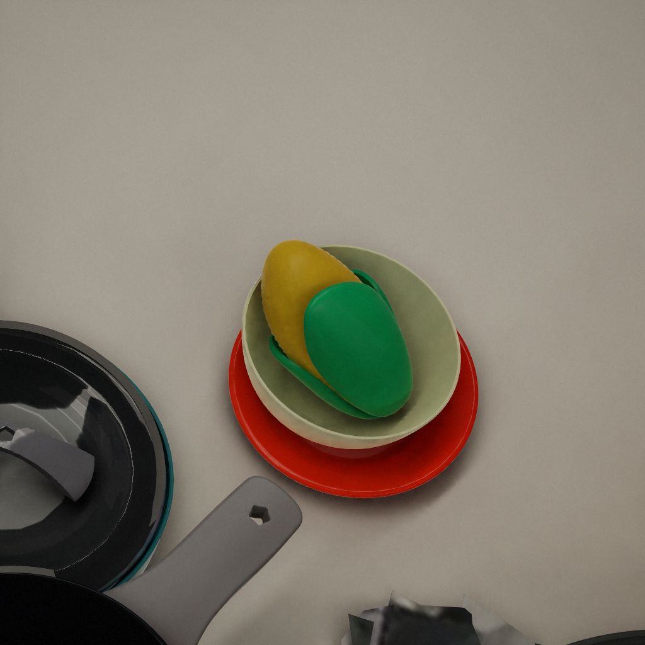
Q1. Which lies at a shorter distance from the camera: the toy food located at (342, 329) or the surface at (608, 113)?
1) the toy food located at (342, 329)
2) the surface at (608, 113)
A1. 1) the toy food located at (342, 329)

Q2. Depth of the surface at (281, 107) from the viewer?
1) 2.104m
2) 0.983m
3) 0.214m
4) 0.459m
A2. 2) 0.983m

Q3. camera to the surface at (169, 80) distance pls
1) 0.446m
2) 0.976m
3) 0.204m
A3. 2) 0.976m

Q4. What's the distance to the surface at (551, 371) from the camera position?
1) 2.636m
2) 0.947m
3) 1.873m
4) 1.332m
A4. 2) 0.947m

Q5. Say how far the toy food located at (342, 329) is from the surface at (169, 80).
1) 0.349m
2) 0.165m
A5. 2) 0.165m

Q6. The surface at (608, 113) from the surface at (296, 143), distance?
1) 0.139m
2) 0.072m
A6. 1) 0.139m

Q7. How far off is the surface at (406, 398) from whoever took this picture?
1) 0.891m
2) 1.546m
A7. 1) 0.891m

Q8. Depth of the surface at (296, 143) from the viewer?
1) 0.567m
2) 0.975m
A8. 2) 0.975m

